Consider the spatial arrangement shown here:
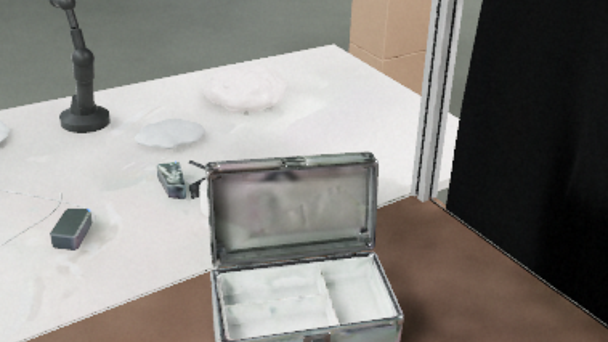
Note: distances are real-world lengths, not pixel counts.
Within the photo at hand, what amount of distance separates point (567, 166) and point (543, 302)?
23.9cm

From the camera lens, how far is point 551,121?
115.7 cm

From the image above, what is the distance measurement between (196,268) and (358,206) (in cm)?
31.8

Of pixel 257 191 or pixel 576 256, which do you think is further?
pixel 576 256

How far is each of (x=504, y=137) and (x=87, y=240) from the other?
0.746 metres

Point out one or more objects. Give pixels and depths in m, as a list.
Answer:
- jointed stand [85,114]: 1.642 m
- silver case [344,188]: 1.103 m

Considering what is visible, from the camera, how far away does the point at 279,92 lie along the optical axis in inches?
69.34

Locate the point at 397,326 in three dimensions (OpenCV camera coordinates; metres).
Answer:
(0.129, 0.216, 0.996)

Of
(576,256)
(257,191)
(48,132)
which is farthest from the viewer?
(48,132)

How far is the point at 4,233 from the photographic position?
1.335m

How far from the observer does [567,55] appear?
1.102 m

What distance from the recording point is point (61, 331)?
113.2cm

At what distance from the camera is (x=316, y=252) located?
1100 millimetres

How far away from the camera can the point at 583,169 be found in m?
1.126

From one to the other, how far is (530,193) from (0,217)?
932 mm

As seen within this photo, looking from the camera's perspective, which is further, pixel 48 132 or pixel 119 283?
pixel 48 132

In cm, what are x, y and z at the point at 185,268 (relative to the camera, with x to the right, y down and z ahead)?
(-19.5, 16.5, 126.1)

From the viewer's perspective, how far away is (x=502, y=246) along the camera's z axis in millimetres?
1311
